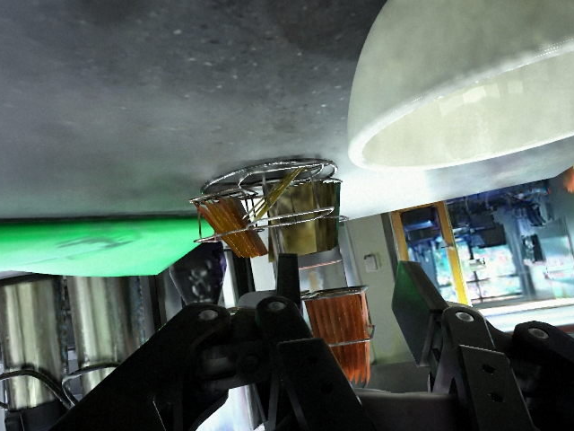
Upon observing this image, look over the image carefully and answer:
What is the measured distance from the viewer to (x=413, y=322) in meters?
0.14

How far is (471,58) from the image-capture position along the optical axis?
11.6cm

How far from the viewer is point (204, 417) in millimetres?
115

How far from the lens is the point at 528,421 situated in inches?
3.22

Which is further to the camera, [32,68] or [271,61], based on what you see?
[271,61]

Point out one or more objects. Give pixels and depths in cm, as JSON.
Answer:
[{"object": "wire rack", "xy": [260, 184], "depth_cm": 43.2}, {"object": "green folded cloth", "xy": [72, 242], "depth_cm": 49.9}]

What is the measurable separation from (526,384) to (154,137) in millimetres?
250

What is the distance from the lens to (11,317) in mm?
919

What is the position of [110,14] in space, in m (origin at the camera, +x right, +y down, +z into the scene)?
(-0.065, -0.074, 0.162)

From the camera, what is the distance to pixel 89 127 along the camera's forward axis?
256 millimetres

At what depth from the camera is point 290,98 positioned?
26.5cm

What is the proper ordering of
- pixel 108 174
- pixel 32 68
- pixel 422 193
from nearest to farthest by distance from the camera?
1. pixel 32 68
2. pixel 108 174
3. pixel 422 193

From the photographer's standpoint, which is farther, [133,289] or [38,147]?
[133,289]

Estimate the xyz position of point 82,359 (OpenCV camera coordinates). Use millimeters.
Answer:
(-404, 285, 865)

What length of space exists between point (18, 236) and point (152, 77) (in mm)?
321

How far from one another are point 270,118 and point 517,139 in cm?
14.9

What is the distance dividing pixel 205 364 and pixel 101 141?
209mm

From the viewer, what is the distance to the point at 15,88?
0.659 ft
